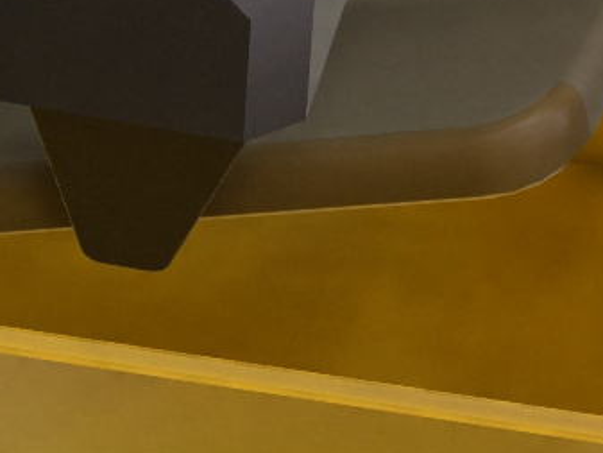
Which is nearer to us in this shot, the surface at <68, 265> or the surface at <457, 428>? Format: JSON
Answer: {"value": "surface at <457, 428>"}
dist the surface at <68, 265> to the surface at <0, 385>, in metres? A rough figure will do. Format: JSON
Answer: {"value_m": 0.22}
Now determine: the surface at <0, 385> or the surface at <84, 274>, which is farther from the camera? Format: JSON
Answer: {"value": "surface at <84, 274>"}
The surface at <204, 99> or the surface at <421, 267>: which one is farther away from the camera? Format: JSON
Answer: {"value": "surface at <421, 267>"}
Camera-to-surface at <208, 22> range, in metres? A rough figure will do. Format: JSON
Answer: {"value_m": 0.47}
